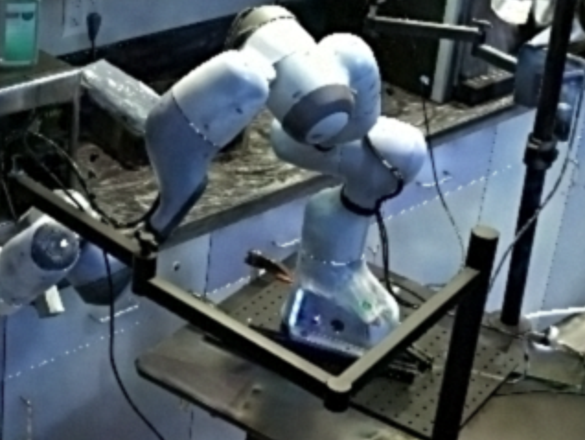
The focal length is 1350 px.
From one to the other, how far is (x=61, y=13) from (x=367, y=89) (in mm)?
1189

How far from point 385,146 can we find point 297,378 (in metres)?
0.705

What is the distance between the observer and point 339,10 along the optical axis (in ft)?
11.149

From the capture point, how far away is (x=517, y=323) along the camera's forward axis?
8.267 feet

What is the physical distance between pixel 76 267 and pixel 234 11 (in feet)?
5.227

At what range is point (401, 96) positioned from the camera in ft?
10.792

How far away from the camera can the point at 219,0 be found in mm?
3325

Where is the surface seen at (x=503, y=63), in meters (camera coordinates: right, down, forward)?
(0.410, -0.306, 2.672)

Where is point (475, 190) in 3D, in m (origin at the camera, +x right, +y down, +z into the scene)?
(0.451, -0.074, 3.396)

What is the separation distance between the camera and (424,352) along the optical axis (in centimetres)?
232.5

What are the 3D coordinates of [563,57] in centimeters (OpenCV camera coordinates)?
(44.9, -27.0, 227.6)

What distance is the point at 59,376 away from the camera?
8.233ft

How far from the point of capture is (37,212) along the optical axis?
188.9 centimetres

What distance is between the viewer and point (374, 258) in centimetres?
310.8

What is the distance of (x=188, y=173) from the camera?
1865 mm

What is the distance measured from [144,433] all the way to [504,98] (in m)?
1.242

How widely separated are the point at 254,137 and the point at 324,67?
3.628ft
